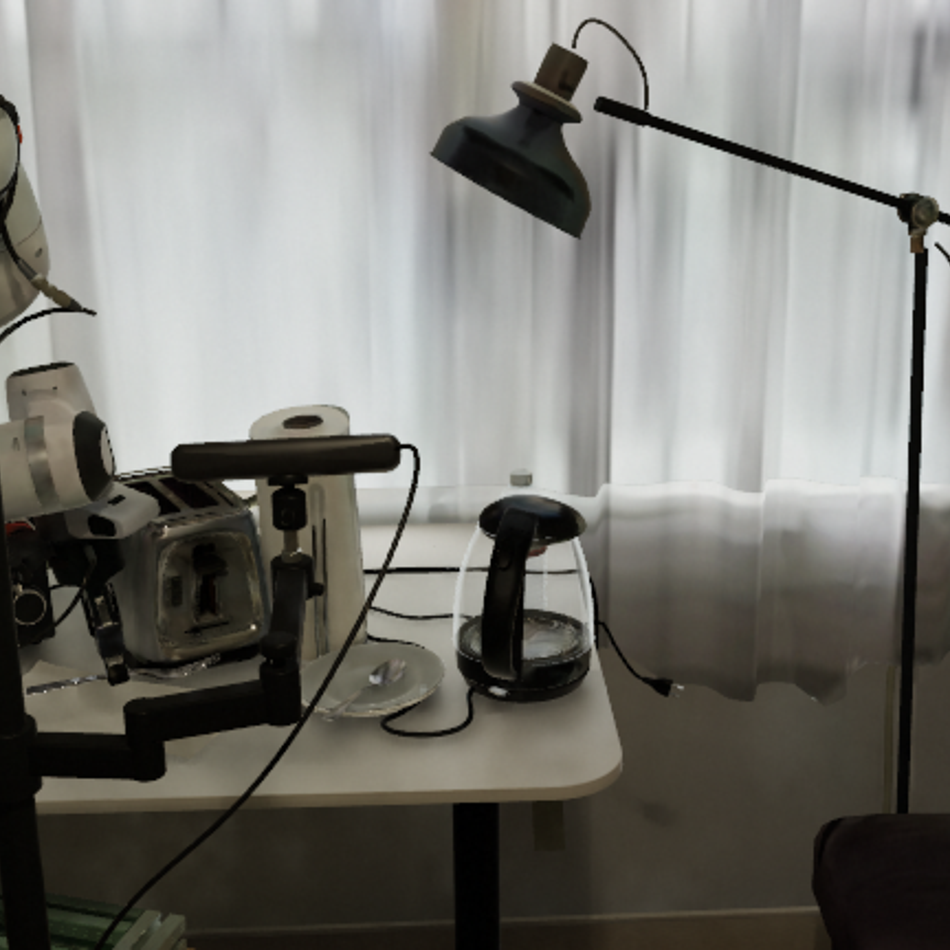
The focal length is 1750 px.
Would the glass kettle seen at (x=546, y=579) make it through a 0.4m-wide passage?
yes
Is the lamp seen at (x=926, y=216) nearer the camera than the glass kettle seen at (x=546, y=579), or is it the reverse?
the glass kettle
In the real world, how long is the glass kettle seen at (x=546, y=579)?
0.22m
